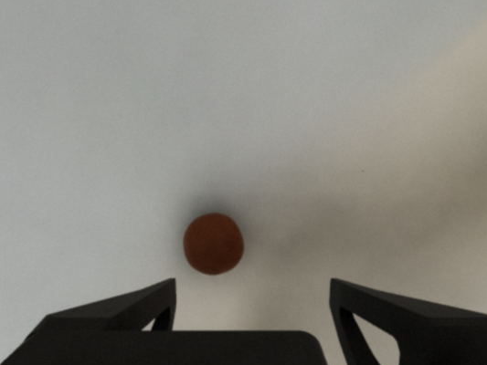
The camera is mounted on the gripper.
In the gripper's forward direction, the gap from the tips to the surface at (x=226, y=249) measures five centimetres.
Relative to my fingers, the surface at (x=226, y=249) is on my left.
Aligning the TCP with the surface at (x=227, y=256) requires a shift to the left.
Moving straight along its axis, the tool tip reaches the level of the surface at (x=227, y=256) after five centimetres.
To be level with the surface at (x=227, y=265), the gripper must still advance five centimetres.
